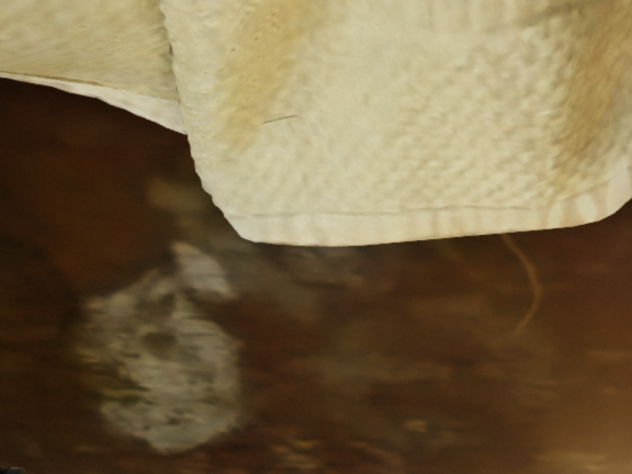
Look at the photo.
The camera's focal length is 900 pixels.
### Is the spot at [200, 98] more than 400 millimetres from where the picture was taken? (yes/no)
no

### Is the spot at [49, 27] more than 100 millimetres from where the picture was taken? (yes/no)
yes

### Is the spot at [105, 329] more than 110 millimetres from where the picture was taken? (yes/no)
yes

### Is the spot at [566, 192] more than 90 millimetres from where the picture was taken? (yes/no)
yes

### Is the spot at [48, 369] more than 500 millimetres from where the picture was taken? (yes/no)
no

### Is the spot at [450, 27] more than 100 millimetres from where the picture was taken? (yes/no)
yes

